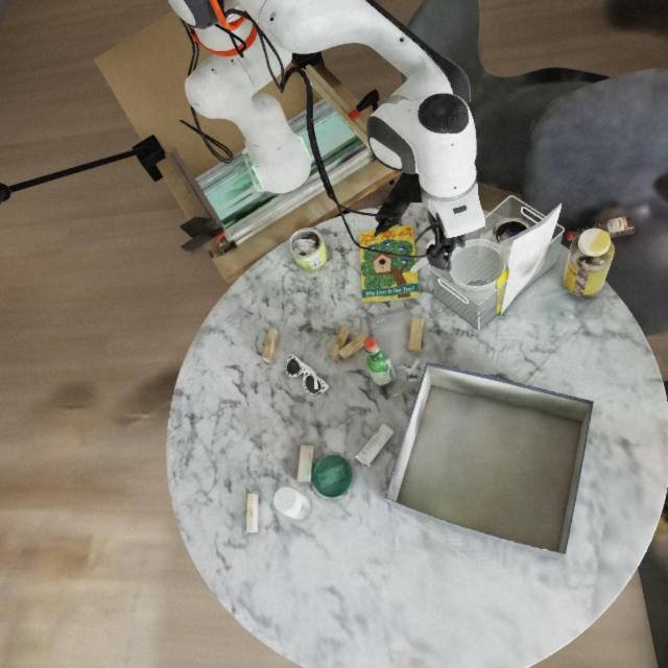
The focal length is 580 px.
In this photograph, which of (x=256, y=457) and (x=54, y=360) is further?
(x=54, y=360)

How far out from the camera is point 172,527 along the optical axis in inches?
79.01

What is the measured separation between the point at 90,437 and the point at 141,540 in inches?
18.57

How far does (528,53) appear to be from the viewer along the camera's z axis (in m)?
2.554

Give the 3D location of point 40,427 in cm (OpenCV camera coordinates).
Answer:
(-116.9, 37.2, 231.3)

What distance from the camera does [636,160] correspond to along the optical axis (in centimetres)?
155.1

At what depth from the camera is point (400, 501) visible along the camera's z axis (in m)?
1.136

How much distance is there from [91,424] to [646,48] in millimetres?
2724

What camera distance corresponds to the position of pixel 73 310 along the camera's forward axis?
2.533 meters

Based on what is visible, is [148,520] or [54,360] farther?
[54,360]

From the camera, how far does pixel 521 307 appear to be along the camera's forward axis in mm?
1253

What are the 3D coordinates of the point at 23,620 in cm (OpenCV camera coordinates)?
(-106.3, 98.1, 199.0)

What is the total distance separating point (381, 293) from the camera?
134.0 cm

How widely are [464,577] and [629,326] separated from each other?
59.8 centimetres

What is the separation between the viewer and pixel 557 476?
1.089 metres

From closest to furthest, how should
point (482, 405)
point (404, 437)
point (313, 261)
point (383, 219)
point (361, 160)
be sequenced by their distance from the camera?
point (383, 219) < point (404, 437) < point (482, 405) < point (313, 261) < point (361, 160)

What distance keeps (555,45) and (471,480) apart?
220.9 centimetres
